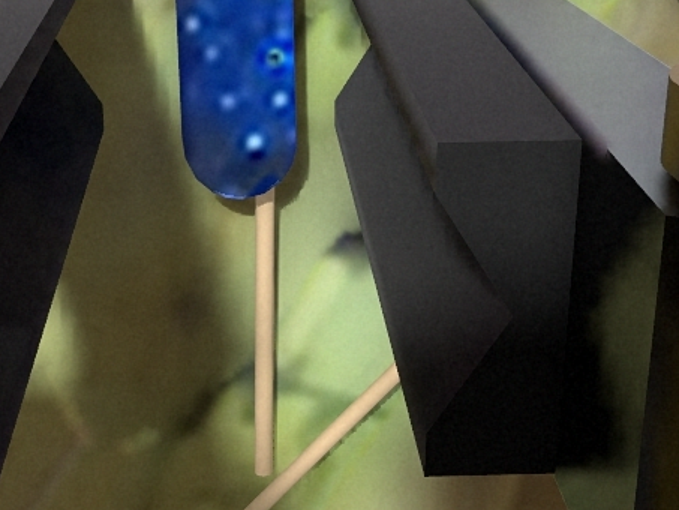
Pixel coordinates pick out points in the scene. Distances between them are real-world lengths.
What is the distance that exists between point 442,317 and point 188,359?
7.4 centimetres

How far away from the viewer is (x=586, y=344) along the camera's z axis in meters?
0.067

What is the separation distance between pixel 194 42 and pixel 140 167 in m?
0.018

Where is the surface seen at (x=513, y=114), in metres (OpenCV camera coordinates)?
(0.010, -0.008, 0.071)

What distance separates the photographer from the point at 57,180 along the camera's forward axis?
0.106 m

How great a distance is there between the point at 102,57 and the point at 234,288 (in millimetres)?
30

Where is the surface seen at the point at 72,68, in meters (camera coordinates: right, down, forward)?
(-0.027, -0.019, 0.129)

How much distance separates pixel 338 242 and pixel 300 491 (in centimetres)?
3.0

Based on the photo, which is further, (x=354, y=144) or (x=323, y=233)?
(x=323, y=233)

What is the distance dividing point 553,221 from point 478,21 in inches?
1.09

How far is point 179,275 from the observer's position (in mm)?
147

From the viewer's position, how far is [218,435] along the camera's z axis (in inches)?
5.94

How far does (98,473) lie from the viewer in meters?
0.151

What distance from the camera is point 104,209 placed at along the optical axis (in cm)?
14.4

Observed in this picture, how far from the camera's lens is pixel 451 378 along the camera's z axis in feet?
0.241

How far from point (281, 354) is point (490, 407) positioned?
7.8cm

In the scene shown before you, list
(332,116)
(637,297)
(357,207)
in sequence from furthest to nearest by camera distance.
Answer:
1. (332,116)
2. (357,207)
3. (637,297)

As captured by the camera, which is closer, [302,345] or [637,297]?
[637,297]

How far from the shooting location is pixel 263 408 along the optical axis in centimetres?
14.7

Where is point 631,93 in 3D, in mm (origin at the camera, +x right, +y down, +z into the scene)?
(16, -9, 72)

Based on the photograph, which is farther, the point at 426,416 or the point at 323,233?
the point at 323,233

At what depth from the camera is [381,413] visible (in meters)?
0.152

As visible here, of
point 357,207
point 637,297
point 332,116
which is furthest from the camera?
point 332,116
